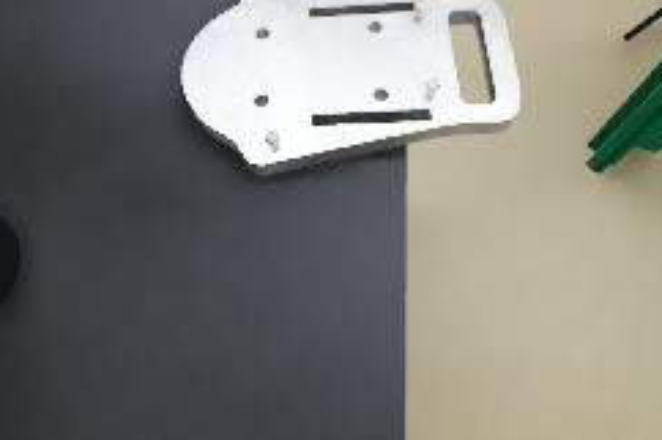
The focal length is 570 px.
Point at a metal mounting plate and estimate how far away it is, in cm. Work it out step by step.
Position in the image: (313, 105)
Endpoints: (183, 89), (508, 30)
Size in the image = √((508 − 183)² + (89 − 30)²) = 330 px
Physical size ≈ 28.2 cm
Depth = focal length × physical size ÷ size in the image = 570 × 28.2 ÷ 330 = 48.7 cm
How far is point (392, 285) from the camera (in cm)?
42.3
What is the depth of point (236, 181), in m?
0.473
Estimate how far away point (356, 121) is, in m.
0.481
